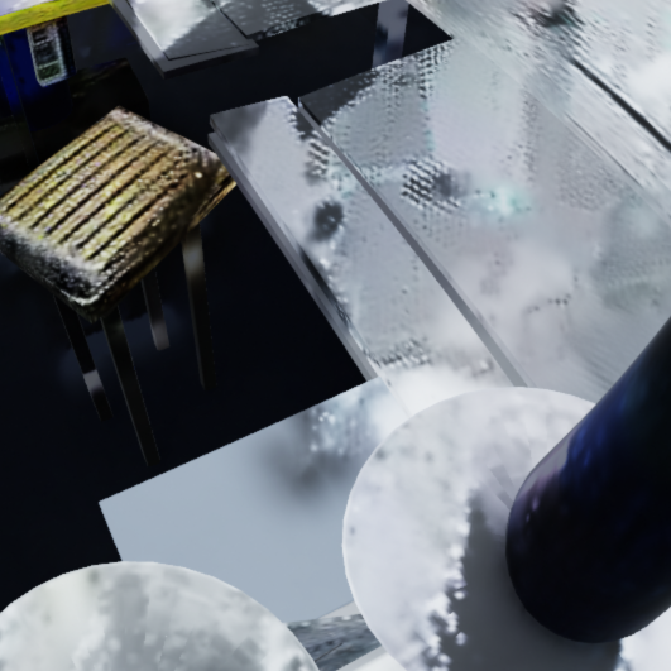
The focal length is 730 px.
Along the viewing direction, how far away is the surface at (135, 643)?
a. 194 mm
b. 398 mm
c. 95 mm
a. 194 mm
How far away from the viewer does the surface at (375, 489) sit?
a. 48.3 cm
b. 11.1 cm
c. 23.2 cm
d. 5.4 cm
c. 23.2 cm
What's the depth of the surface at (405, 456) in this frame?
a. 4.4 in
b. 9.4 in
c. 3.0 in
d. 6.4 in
b. 9.4 in
